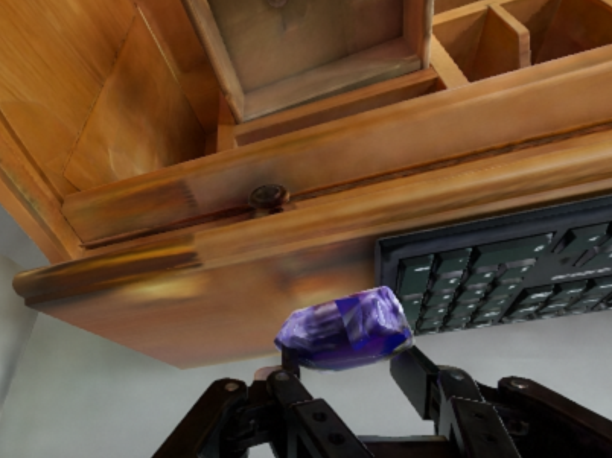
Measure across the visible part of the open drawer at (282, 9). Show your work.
True span ≈ 20.2 cm
Edges: (184, 9), (433, 9)
Span in the image = 433 - 184 = 249 px
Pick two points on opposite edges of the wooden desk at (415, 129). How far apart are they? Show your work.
True span ≈ 3.8 cm
Edges: (407, 100), (424, 162)
Span in the image = sqrt((424 - 407)^2 + (162 - 100)^2) = 64 px
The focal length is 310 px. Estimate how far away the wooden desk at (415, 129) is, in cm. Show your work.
Distance = focal length * true span / span in the image = 310 * 3.8 / 64 = 18.4 cm
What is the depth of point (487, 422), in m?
0.08
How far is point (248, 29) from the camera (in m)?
0.31
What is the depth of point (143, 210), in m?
0.22
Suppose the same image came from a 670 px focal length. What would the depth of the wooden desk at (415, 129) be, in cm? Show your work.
Distance = focal length * true span / span in the image = 670 * 3.8 / 64 = 39.8 cm
